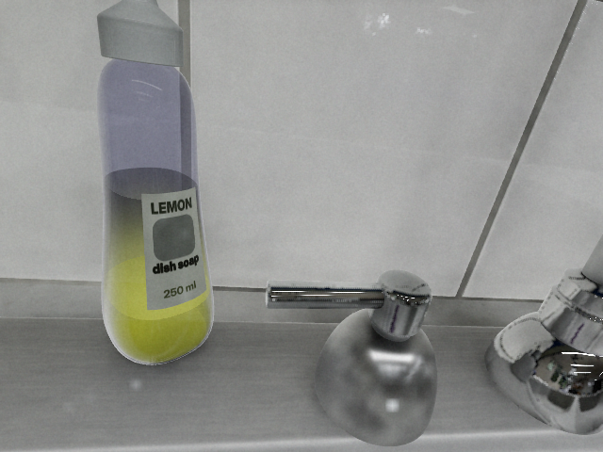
What's the range from the camera to the faucet handle seen at (399, 298)? Answer in a sentence.
In this image, the depth of the faucet handle seen at (399, 298) is roughly 0.131 metres.
In terms of distance to the camera, which is greater: the spot at (601, 445) or the dish soap bottle seen at (144, 184)? Answer in a sentence.
Checking the spot at (601, 445) against the dish soap bottle seen at (144, 184), the farther from the camera turns out to be the spot at (601, 445).
how far away is the spot at (533, 375) from the camera in this shot
Answer in a sentence.
Along the camera's viewing axis, the spot at (533, 375) is 0.163 metres out.
From the camera, how far is the spot at (93, 403)? Answer in a sentence.
In camera coordinates, the spot at (93, 403) has a depth of 0.141 metres.
Guess how far the spot at (149, 395) is from the lens. Answer in a sentence.
The depth at the spot at (149, 395) is 0.148 metres.
